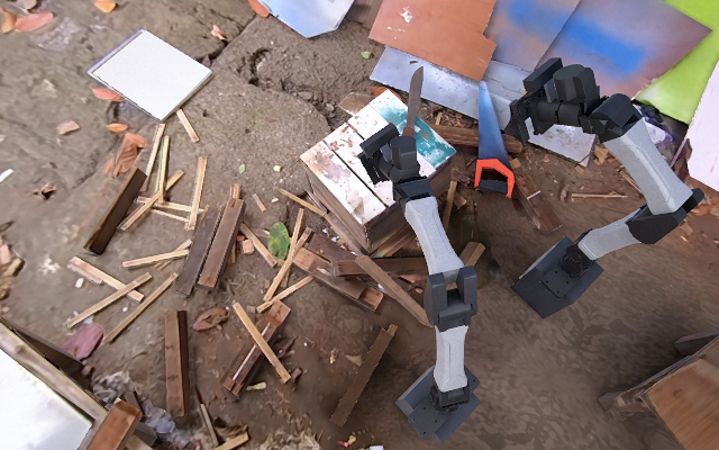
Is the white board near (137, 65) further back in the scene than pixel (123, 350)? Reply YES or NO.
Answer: YES
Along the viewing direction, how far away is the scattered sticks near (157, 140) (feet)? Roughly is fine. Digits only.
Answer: 6
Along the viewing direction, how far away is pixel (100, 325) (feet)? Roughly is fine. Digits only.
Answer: 5
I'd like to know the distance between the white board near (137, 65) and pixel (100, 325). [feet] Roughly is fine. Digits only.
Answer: 3
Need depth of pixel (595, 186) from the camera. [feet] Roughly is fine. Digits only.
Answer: 6
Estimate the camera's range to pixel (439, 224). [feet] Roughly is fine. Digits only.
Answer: 3
